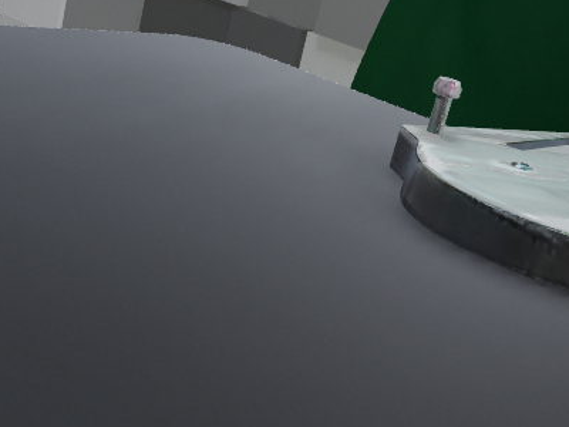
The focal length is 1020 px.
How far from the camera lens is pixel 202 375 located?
25.2 cm

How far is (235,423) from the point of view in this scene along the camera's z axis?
0.234 meters

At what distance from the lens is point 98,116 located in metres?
0.460

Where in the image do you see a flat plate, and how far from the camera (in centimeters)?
(505, 215), 38.5 centimeters

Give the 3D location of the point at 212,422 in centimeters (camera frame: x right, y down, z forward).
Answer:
(-1.6, 4.7, 23.2)

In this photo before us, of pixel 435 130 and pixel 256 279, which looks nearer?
pixel 256 279

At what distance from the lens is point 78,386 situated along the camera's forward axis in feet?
0.767

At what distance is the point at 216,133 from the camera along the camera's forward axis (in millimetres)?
481

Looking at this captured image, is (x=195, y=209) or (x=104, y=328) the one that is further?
(x=195, y=209)

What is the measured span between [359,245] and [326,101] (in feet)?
0.833

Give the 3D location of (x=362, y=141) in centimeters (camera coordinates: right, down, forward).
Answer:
(4.1, -3.8, 53.7)

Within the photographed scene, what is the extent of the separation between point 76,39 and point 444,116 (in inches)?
9.62

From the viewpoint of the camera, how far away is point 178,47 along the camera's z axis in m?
0.669

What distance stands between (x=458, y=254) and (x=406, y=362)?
0.114m

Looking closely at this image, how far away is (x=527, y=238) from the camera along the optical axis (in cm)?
38.2

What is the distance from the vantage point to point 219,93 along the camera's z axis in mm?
566

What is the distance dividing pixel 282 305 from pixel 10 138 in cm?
15.1

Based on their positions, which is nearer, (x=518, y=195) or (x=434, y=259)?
(x=434, y=259)
